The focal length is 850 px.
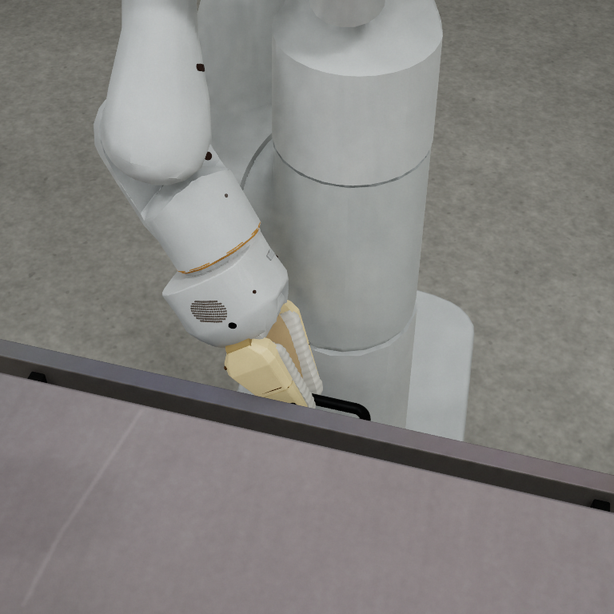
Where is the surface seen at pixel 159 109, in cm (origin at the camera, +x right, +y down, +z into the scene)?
(-10.4, -14.0, 60.0)

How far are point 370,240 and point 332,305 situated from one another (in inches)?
3.53

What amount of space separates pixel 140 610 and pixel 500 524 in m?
0.21

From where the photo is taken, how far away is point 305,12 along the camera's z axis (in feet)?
2.12

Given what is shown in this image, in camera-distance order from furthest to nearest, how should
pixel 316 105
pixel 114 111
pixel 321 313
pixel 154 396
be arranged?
pixel 321 313 > pixel 154 396 > pixel 316 105 > pixel 114 111

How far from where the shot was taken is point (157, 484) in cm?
51.5

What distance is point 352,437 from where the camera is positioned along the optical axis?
2.271ft

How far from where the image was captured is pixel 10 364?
0.74 metres

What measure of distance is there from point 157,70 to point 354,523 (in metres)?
0.34

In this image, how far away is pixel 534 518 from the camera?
0.51 meters

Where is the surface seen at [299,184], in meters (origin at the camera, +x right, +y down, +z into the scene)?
(-0.006, -0.103, 0.714)

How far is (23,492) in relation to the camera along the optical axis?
0.51 meters

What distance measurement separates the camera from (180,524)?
19.59 inches

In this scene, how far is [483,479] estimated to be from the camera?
0.69m

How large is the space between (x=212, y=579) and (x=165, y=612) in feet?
0.10

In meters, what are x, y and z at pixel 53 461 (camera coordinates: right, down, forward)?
(-0.157, 0.096, 0.524)

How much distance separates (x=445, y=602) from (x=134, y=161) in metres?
0.36

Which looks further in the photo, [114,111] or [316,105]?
[316,105]

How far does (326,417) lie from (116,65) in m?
0.32

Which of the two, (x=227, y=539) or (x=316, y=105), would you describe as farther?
(x=316, y=105)

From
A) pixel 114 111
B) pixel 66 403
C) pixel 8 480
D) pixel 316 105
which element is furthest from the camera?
pixel 316 105

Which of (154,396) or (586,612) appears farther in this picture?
(154,396)

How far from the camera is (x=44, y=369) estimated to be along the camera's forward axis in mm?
735
